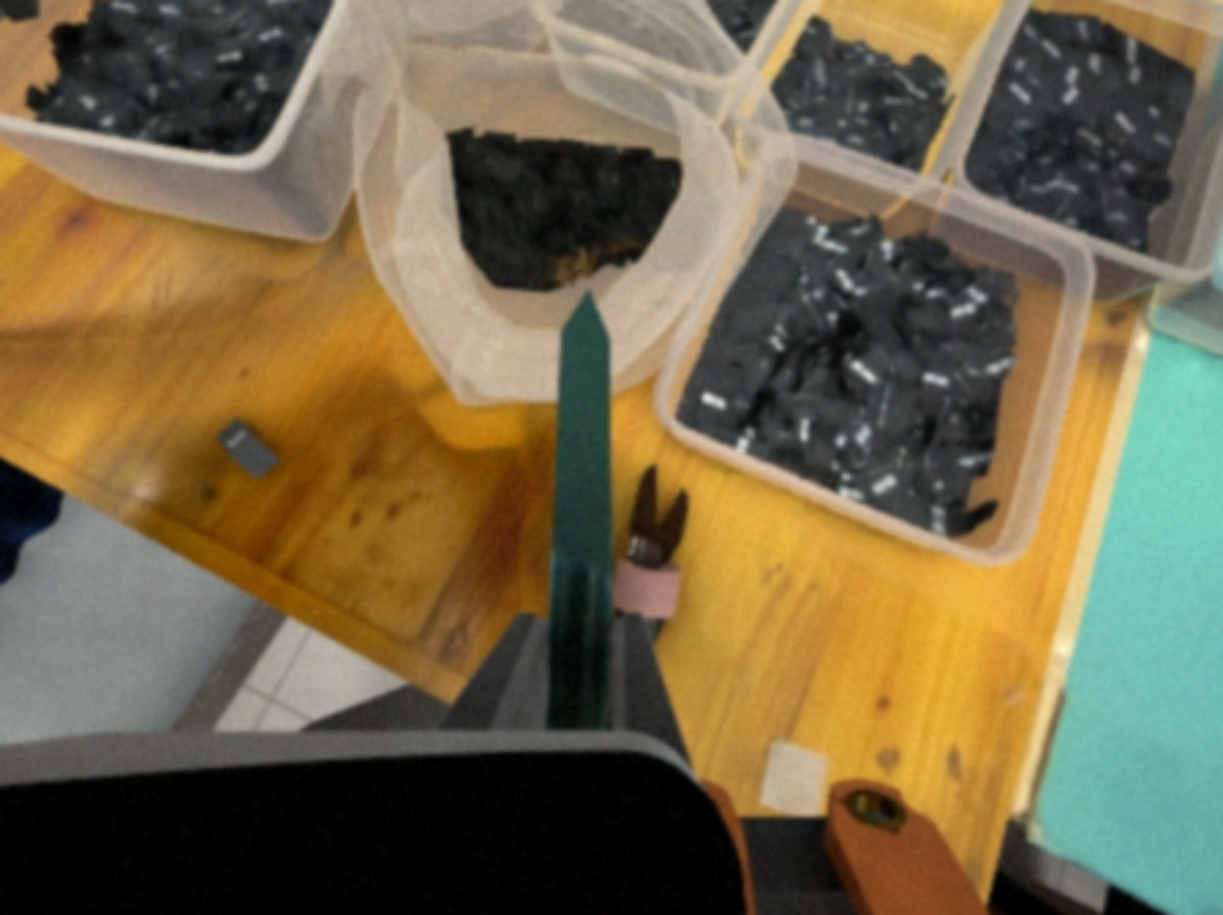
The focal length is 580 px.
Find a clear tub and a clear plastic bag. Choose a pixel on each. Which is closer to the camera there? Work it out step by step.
Clear tub: at (979, 221), depth: about 26.7 cm
Clear plastic bag: at (581, 28), depth: about 22.8 cm
Depths: 22.8 < 26.7
Answer: clear plastic bag
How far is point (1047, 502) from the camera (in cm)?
27.1
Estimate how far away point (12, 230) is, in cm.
31.4
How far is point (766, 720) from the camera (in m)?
0.25
